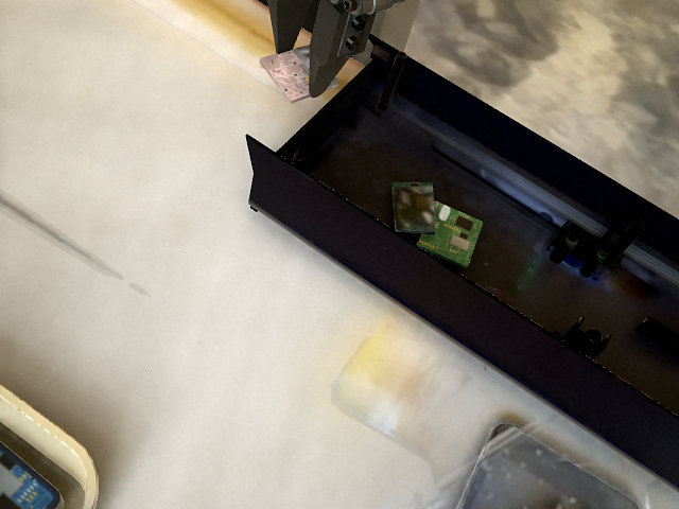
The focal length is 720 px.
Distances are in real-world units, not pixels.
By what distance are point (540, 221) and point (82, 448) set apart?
0.913ft

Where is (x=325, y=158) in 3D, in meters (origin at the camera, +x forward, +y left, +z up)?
(0.415, 0.008, 0.055)

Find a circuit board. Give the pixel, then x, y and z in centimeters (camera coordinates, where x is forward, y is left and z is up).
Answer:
(292, 76), at (33.6, 2.2, 8.3)

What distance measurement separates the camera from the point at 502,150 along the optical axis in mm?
426

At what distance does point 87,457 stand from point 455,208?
0.240 metres

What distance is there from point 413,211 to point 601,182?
0.349 feet

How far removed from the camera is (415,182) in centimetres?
41.3

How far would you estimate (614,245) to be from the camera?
40.2 cm

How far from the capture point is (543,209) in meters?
0.427

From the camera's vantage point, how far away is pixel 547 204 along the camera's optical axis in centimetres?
42.7

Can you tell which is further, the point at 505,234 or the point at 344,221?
the point at 505,234

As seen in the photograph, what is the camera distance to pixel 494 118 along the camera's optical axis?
0.414 metres

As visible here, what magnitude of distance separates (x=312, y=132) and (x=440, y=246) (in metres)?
0.093

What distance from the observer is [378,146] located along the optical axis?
42.8 centimetres

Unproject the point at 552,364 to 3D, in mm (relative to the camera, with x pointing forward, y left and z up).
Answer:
(329, -97, -50)

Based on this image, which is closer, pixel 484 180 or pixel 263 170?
pixel 263 170

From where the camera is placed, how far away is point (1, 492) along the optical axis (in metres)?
0.275

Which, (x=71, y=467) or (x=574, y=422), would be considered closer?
(x=71, y=467)
